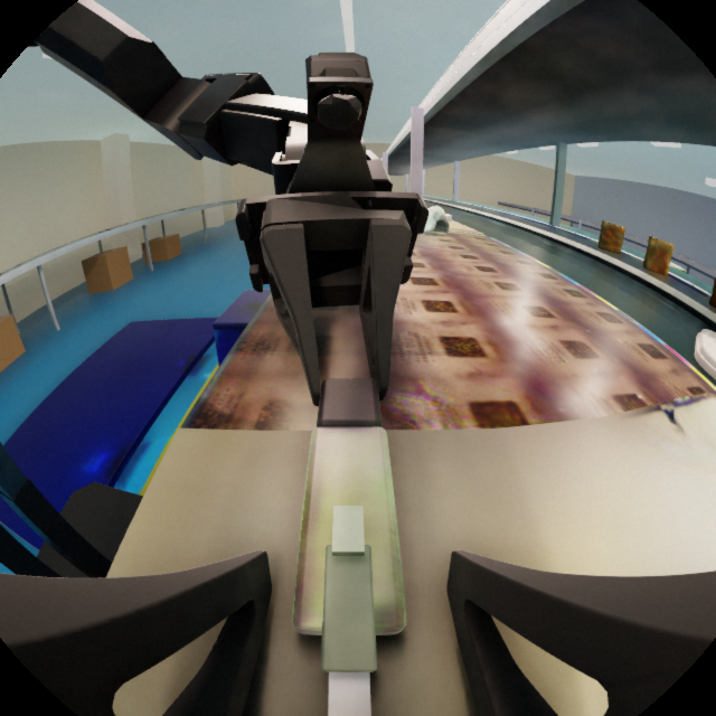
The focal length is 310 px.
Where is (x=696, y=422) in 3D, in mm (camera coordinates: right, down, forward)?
(200, 38, 104)

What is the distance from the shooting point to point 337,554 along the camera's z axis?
0.07 m

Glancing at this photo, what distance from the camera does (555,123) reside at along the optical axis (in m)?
0.86

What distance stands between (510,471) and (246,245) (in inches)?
6.85

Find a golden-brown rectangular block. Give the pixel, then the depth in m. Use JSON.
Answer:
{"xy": [655, 261], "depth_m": 0.651}

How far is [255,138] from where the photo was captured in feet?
0.79

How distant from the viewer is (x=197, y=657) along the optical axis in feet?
0.15

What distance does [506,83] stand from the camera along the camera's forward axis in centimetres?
60.7

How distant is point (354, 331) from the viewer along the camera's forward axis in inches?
7.88

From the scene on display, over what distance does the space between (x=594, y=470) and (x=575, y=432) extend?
0.074ft

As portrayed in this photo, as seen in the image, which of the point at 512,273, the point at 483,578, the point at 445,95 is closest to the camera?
the point at 483,578

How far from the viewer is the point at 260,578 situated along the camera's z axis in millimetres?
60

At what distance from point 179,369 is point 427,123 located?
1.91 metres

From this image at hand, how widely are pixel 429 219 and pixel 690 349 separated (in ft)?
1.72

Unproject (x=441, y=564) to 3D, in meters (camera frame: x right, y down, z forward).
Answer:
(0.024, 0.059, 0.074)

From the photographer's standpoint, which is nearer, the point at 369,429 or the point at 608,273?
the point at 369,429

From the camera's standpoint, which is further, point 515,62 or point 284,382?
point 515,62

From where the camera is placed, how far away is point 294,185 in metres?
0.14
